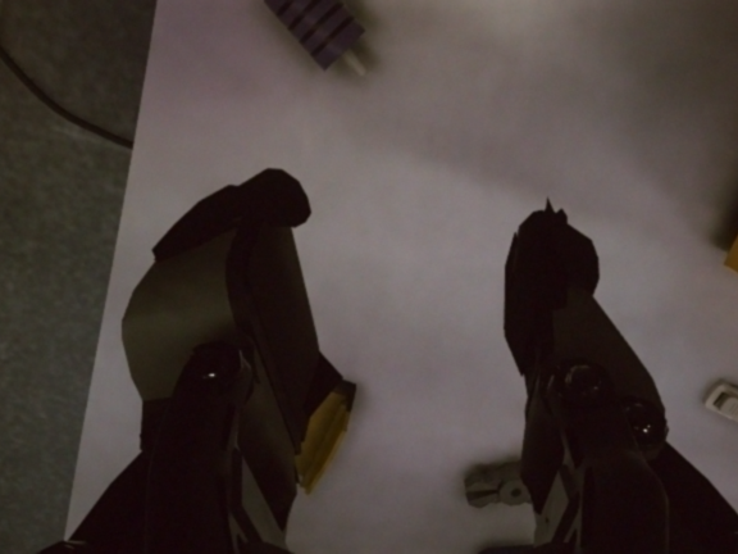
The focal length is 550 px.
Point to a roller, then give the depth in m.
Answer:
(314, 21), 0.202 m

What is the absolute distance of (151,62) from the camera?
226 millimetres

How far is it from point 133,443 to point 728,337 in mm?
318

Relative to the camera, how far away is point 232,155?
0.24 meters

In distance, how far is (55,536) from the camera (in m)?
1.14

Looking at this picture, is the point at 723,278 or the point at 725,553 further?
the point at 723,278

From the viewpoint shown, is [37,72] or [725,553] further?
[37,72]

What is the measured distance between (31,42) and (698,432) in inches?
36.26

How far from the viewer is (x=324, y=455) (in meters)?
0.28

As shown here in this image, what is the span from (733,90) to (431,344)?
180mm

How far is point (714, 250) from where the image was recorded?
0.876 ft

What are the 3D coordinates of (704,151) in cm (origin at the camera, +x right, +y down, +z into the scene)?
(15.5, -5.8, 24.8)

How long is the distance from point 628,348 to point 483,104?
16.5 cm

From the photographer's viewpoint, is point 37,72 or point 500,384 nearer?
point 500,384

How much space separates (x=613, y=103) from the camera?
0.24m

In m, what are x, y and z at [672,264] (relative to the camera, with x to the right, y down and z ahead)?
(0.151, -0.006, 0.269)

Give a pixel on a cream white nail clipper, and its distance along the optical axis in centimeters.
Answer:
(721, 402), 29.2 centimeters

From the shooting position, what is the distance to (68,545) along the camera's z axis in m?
0.08

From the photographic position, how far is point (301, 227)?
0.25 m
